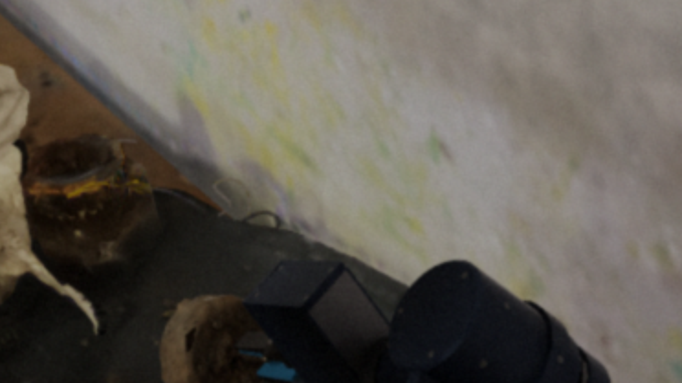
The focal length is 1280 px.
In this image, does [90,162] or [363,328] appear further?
[90,162]

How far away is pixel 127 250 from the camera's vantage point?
44.06 inches

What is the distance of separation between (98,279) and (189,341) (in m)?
0.19

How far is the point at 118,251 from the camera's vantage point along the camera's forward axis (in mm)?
1094

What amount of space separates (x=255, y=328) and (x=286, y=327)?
0.607ft

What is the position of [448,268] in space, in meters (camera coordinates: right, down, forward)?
(0.056, 0.040, 0.672)

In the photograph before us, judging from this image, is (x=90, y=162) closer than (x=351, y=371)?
No

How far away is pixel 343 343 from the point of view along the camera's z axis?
80.6 centimetres

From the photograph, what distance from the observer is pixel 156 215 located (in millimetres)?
1160

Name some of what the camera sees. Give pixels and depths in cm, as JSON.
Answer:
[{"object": "dirty brown cylinder", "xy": [76, 182], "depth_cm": 108.6}]

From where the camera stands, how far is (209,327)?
3.225 feet

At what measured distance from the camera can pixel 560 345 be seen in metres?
0.67

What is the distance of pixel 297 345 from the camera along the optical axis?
32.89 inches

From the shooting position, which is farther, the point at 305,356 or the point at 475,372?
the point at 305,356

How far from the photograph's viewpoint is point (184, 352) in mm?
973

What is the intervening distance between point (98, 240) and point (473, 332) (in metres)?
0.55

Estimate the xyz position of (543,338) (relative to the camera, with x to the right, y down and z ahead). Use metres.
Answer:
(0.103, 0.075, 0.665)

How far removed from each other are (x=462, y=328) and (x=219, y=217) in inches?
22.53
